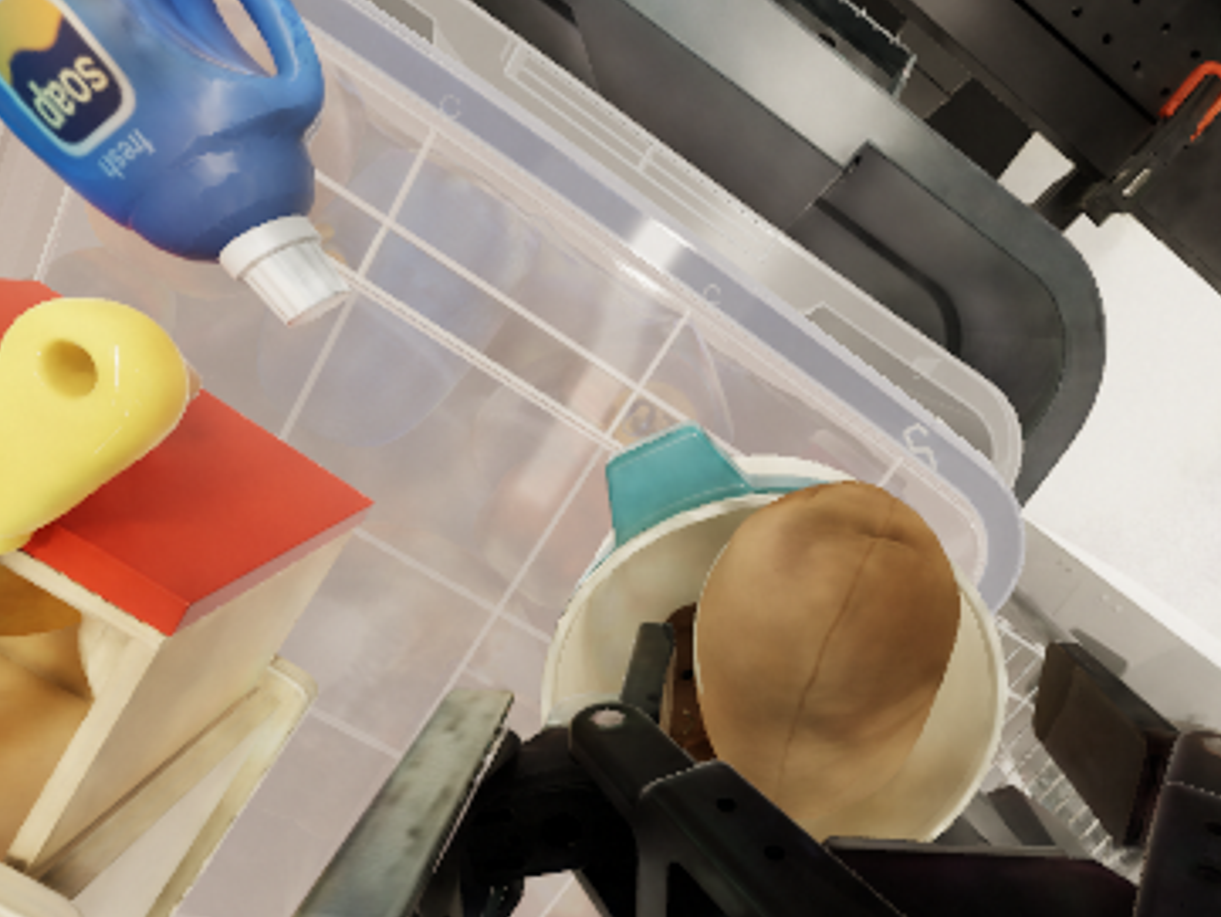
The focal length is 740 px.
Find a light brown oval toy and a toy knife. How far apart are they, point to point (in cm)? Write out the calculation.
Light brown oval toy: pixel (833, 610), depth ≈ 13.1 cm
Toy knife: pixel (65, 380), depth ≈ 12.7 cm
Offset in the image plane ≈ 13.8 cm
Depth offset = 13.1 − 12.7 = 0.4 cm
Distance = √(offset in the image plane² + depth offset²) = √(13.8² + 0.4²) = 13.8 cm
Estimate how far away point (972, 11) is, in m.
0.462
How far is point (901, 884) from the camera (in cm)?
8.4
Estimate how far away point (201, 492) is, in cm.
18.3
